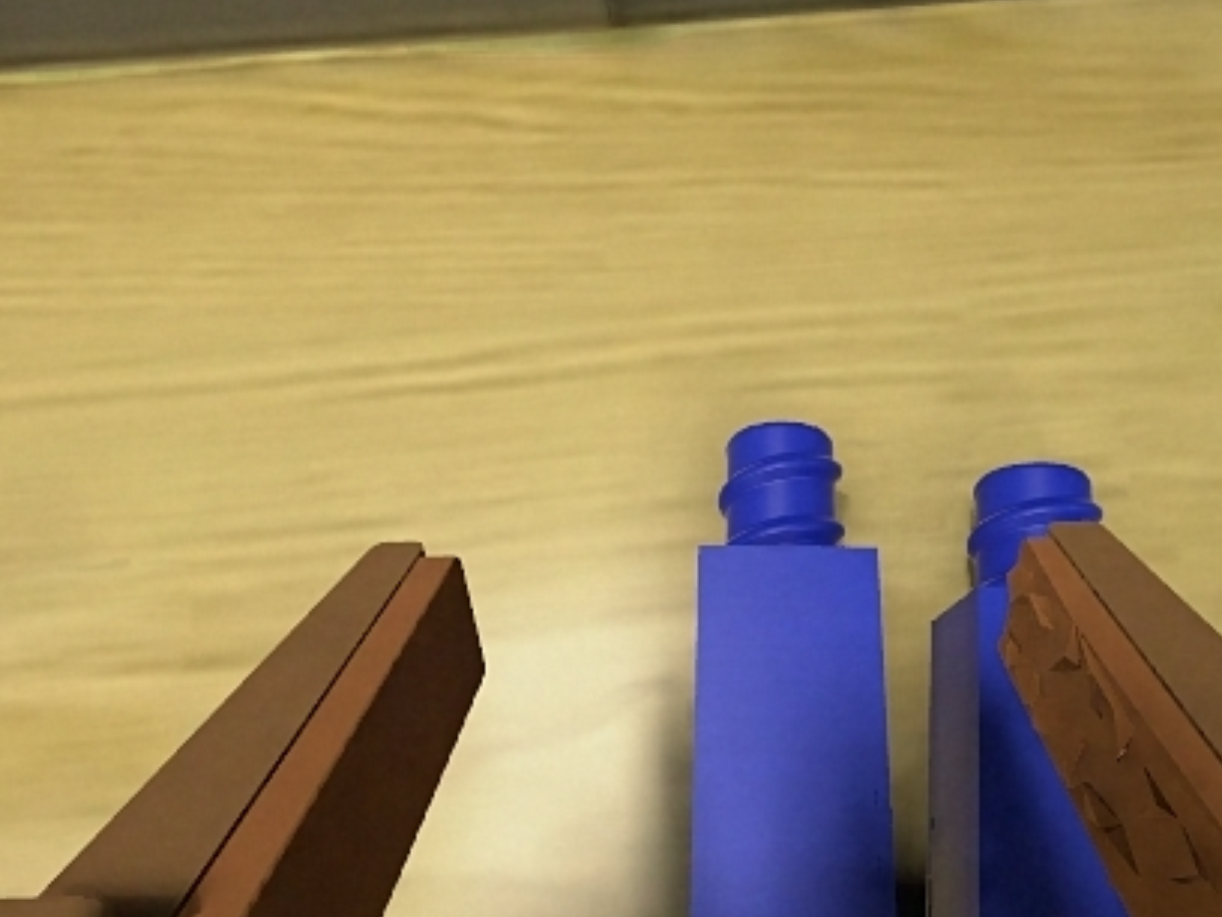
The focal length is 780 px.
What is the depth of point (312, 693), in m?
0.047
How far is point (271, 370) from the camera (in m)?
0.171
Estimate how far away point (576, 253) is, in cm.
18.0
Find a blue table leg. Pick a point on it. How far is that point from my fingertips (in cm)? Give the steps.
Where the fingertips would meet: at (734, 606), depth ≈ 6.5 cm
Blue table leg: at (819, 771), depth ≈ 11.7 cm
Forward = object depth - fingertip depth = 11.7 - 6.5 = 5.2 cm
Right of the fingertips ≈ 1.4 cm
Down from the fingertips ≈ 2.9 cm
Straight-line distance = sqrt(forward^2 + right^2 + down^2) = sqrt(5.2^2 + 1.4^2 + 2.9^2) = 6.1 cm
